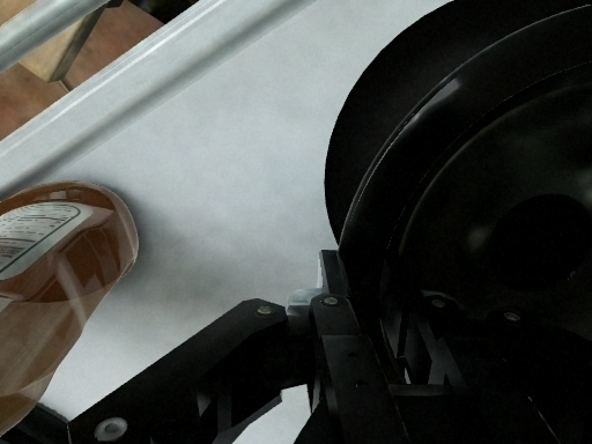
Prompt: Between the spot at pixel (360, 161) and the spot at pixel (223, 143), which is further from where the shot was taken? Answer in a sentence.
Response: The spot at pixel (360, 161) is deeper.

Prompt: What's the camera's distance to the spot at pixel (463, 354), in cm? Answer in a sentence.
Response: That's 9.6 cm.

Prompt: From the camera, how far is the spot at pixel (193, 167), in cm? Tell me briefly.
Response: Depth: 22.6 cm.

